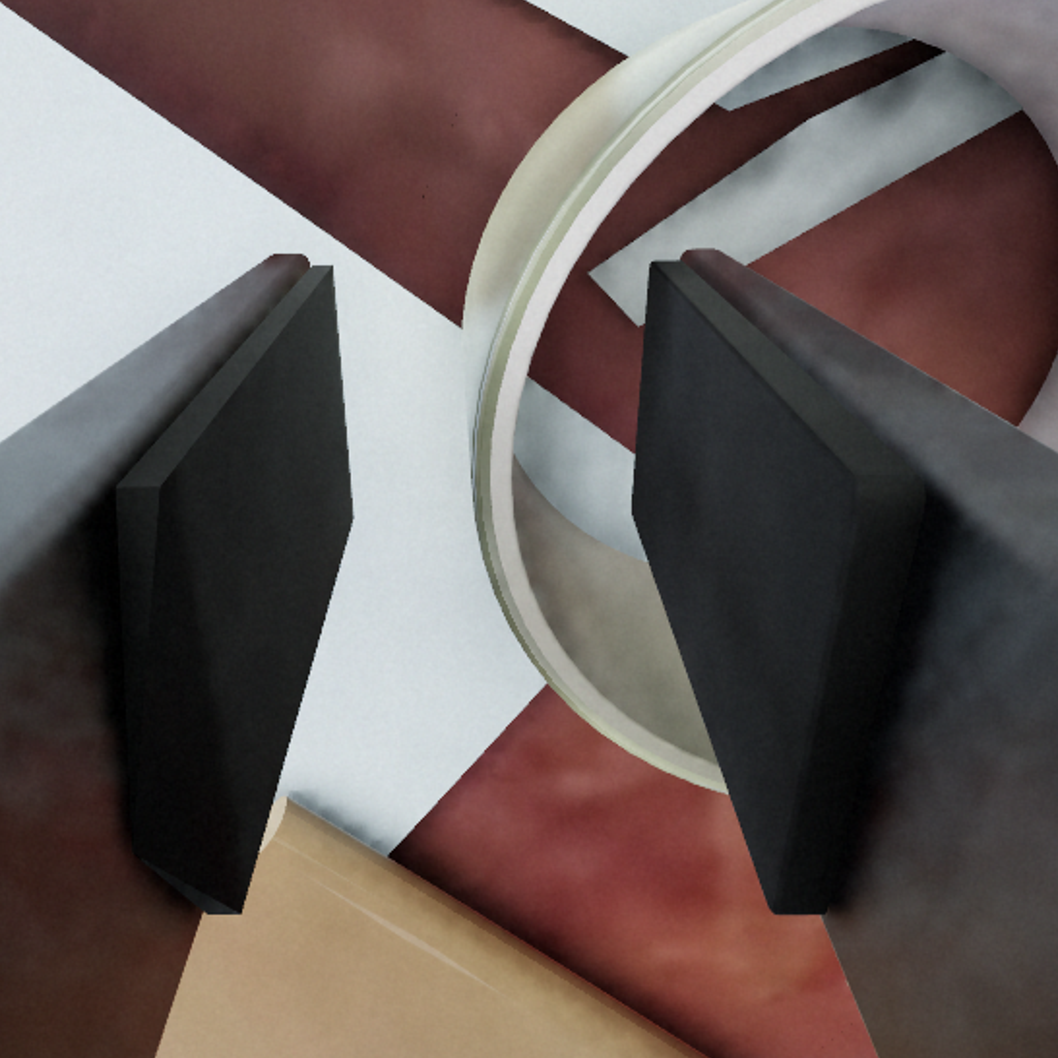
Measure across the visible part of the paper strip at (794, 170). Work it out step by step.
Real size ≈ 1.3 cm
Edges: (777, 139), (823, 220)
Size in pixels = √((823 - 777)² + (220 - 139)²) = 93 px
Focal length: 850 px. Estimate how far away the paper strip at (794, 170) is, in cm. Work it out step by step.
Distance = focal length × real size / size in pixels = 850 × 1.3 / 93 = 11.9 cm
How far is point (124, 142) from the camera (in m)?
0.111
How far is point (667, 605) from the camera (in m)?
0.077
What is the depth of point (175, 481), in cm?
4.0
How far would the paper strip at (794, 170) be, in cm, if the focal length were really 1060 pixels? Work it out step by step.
Distance = focal length × real size / size in pixels = 1060 × 1.3 / 93 = 14.8 cm
